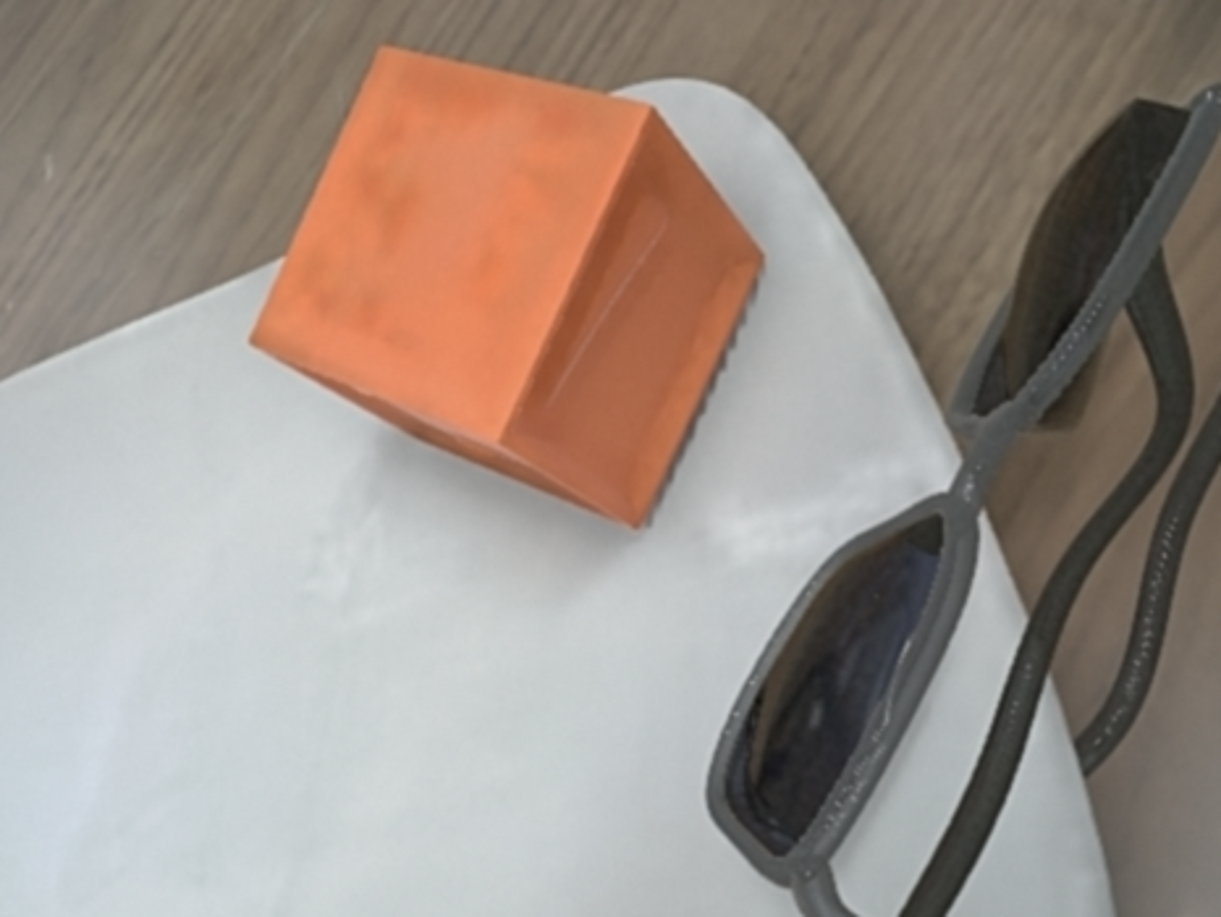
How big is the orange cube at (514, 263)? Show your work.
True span ≈ 7.5 cm
Edge pixels: (322, 177), (720, 355)
Span in the image = √((720 - 322)² + (355 - 177)²) = 436 px
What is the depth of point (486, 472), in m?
0.27
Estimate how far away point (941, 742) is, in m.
0.20
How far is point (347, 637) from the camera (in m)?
0.27
